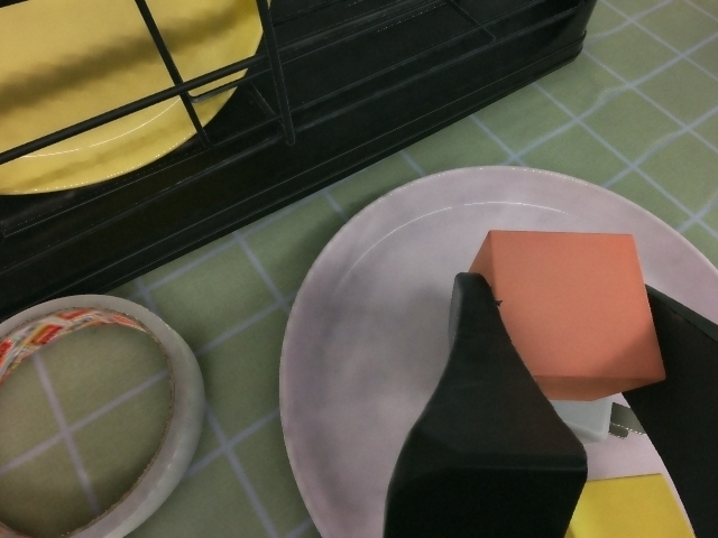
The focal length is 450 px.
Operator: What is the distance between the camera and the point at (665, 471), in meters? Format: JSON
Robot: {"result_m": 0.161}
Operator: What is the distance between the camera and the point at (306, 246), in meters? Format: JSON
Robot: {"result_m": 0.211}
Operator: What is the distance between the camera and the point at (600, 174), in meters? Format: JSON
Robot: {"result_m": 0.228}
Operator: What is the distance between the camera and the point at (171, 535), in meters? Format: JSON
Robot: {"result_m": 0.159}
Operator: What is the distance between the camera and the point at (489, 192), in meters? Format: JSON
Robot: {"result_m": 0.211}
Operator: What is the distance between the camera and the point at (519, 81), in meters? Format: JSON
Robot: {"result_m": 0.247}
